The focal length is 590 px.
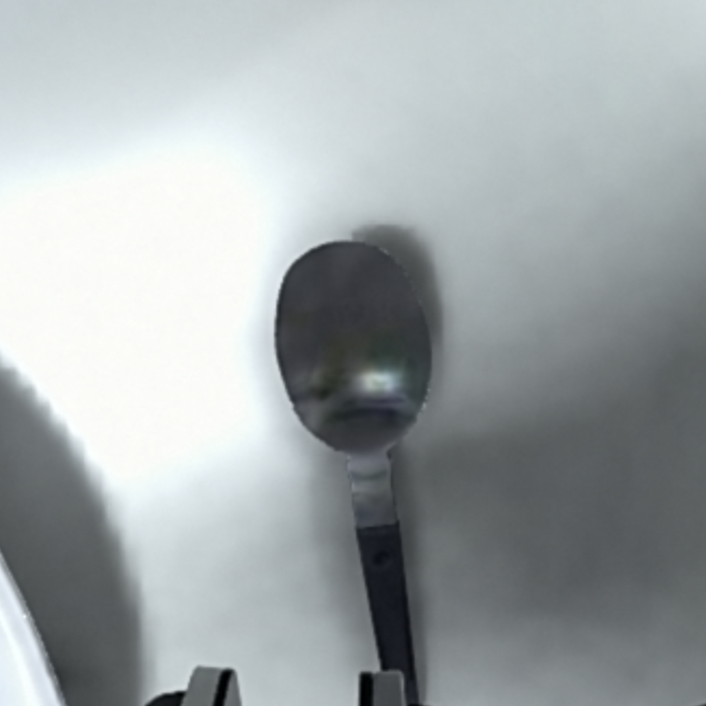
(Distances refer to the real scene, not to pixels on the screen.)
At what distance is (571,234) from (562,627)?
13.1 centimetres

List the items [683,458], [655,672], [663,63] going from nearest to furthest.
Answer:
[663,63] < [683,458] < [655,672]

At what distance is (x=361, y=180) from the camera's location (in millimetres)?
148

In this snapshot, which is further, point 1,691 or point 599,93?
point 1,691

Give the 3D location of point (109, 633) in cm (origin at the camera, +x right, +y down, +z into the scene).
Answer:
(-8.6, 10.1, 18.0)

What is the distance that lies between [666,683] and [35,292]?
26.8cm

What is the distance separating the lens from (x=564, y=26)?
138 mm

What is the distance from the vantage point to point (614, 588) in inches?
6.93

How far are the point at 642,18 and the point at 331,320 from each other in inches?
5.00

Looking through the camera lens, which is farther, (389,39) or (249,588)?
(249,588)

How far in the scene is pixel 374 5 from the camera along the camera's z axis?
0.452 ft

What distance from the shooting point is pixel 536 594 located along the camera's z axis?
176 millimetres

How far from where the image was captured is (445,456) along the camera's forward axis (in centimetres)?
16.5

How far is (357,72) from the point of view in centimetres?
14.2

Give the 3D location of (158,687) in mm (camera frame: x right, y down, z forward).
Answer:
(-71, 125, 186)

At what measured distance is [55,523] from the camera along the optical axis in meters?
0.171

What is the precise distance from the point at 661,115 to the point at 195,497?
17.8 centimetres
